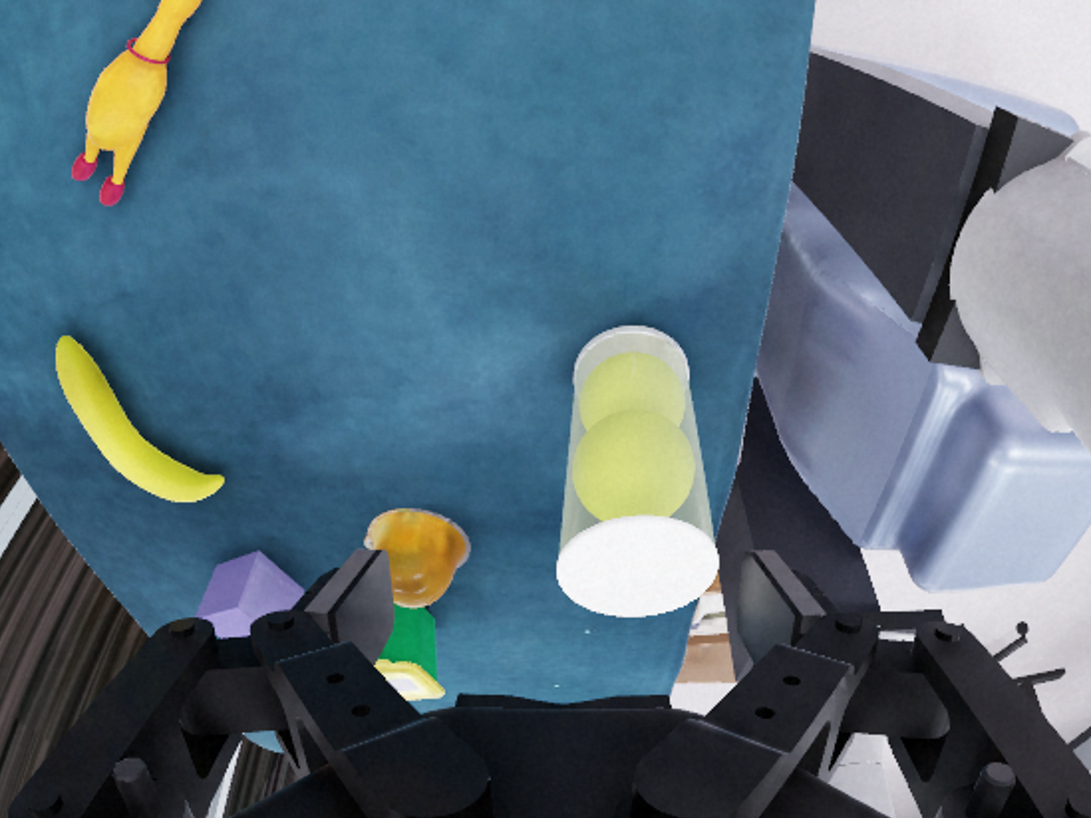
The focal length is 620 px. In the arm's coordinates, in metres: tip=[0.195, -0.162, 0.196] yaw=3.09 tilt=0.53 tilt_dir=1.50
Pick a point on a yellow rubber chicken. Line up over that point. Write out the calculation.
Yellow rubber chicken: pixel (144, 92)
Going straight down, the gripper lands at: (573, 216)
Error right in the image ≈ -0.227 m
Error up in the image ≈ 0.105 m
Image right, in the arm's axes = (cos(yaw), sin(yaw)) = (cos(3.09), sin(3.09)) = (-0.999, 0.052)
Image up, in the arm's axes = (-sin(yaw), cos(yaw)) = (-0.052, -0.999)
Move = error right · image right + error up · image up = -0.227 · (-0.999, 0.052) + 0.105 · (-0.052, -0.999) = (0.221, -0.117) m
Goal = tip + move = (0.195, -0.162) + (0.221, -0.117) = (0.416, -0.279) m
Distance to move = √(0.221² + (-0.117)²) = 0.250 m
Lined up already (within 0.02 m)? 0.250 ≥ 0.02, so no
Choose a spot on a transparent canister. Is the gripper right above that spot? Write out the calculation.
Transparent canister: pixel (644, 386)
Going straight down, the gripper lands at: (573, 216)
Error right in the image ≈ 0.039 m
Error up in the image ≈ -0.068 m
Image right, in the arm's axes = (cos(yaw), sin(yaw)) = (cos(3.09), sin(3.09)) = (-0.999, 0.052)
Image up, in the arm's axes = (-sin(yaw), cos(yaw)) = (-0.052, -0.999)
Move = error right · image right + error up · image up = 0.039 · (-0.999, 0.052) + (-0.068) · (-0.052, -0.999) = (-0.035, 0.070) m
Goal = tip + move = (0.195, -0.162) + (-0.035, 0.070) = (0.160, -0.092) m
Distance to move = √((-0.035)² + 0.070²) = 0.078 m
Lined up (within 0.02 m)? 0.078 ≥ 0.02, so no
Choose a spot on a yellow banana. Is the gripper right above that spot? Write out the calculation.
Yellow banana: pixel (116, 427)
Going straight down, the gripper lands at: (573, 216)
Error right in the image ≈ -0.358 m
Error up in the image ≈ -0.132 m
Image right, in the arm's axes = (cos(yaw), sin(yaw)) = (cos(3.09), sin(3.09)) = (-0.999, 0.052)
Image up, in the arm's axes = (-sin(yaw), cos(yaw)) = (-0.052, -0.999)
Move = error right · image right + error up · image up = -0.358 · (-0.999, 0.052) + (-0.132) · (-0.052, -0.999) = (0.365, 0.113) m
Goal = tip + move = (0.195, -0.162) + (0.365, 0.113) = (0.560, -0.049) m
Distance to move = √(0.365² + 0.113²) = 0.382 m
Lined up (within 0.02 m)? 0.382 ≥ 0.02, so no
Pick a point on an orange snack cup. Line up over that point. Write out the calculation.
Orange snack cup: pixel (438, 543)
Going straight down, the gripper lands at: (573, 216)
Error right in the image ≈ -0.106 m
Error up in the image ≈ -0.260 m
Image right, in the arm's axes = (cos(yaw), sin(yaw)) = (cos(3.09), sin(3.09)) = (-0.999, 0.052)
Image up, in the arm's axes = (-sin(yaw), cos(yaw)) = (-0.052, -0.999)
Move = error right · image right + error up · image up = -0.106 · (-0.999, 0.052) + (-0.260) · (-0.052, -0.999) = (0.119, 0.254) m
Goal = tip + move = (0.195, -0.162) + (0.119, 0.254) = (0.314, 0.092) m
Distance to move = √(0.119² + 0.254²) = 0.280 m
Lined up already (within 0.02 m)? 0.280 ≥ 0.02, so no
